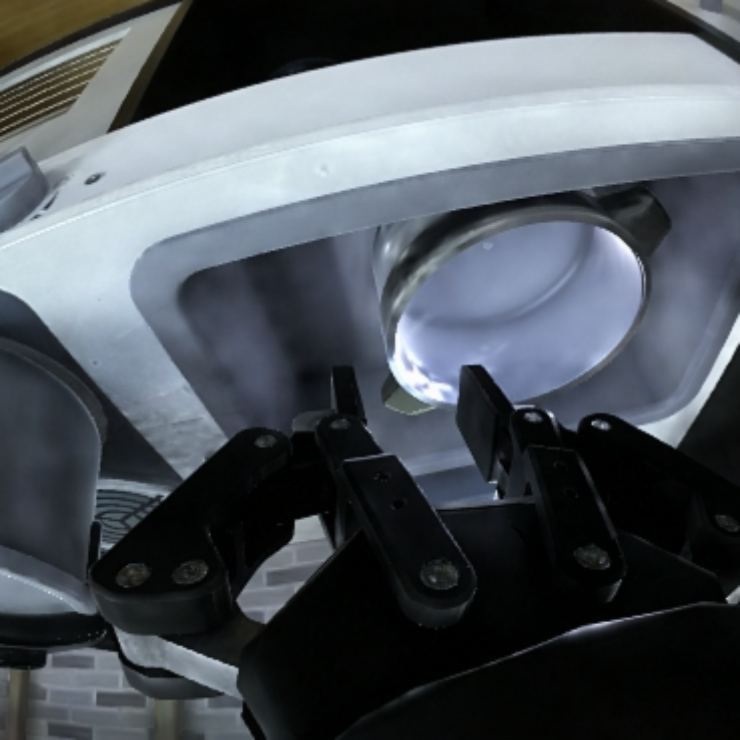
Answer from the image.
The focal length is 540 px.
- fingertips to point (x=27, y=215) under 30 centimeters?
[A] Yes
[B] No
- A
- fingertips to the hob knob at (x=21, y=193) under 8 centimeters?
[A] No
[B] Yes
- A
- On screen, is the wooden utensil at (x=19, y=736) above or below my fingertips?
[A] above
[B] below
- B
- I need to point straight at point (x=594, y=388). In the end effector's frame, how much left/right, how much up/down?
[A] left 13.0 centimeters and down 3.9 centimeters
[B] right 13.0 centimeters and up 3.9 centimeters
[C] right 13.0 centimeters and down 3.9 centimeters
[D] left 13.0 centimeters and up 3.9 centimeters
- C
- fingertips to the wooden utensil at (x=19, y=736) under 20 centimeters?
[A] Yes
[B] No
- B
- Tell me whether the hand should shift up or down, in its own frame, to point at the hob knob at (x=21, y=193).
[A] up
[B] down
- A
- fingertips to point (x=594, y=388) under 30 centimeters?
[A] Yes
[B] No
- A
